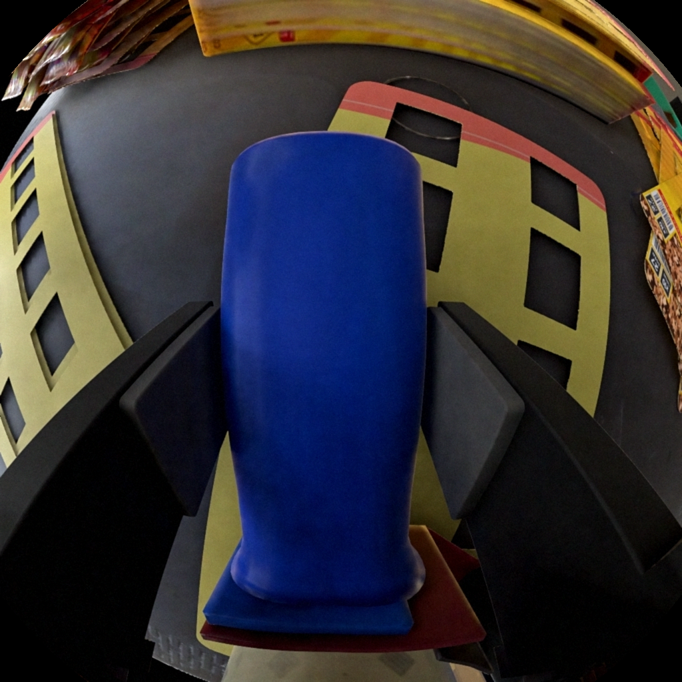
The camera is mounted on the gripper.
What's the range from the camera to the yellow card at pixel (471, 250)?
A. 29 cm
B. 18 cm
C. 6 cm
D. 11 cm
D. 11 cm
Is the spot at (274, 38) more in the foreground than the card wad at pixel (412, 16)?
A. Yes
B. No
B. No
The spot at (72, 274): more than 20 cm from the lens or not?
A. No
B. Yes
A. No
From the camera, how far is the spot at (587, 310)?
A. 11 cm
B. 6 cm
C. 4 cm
A. 11 cm
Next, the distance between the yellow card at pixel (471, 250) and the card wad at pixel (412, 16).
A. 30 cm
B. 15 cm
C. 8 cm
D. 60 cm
B. 15 cm
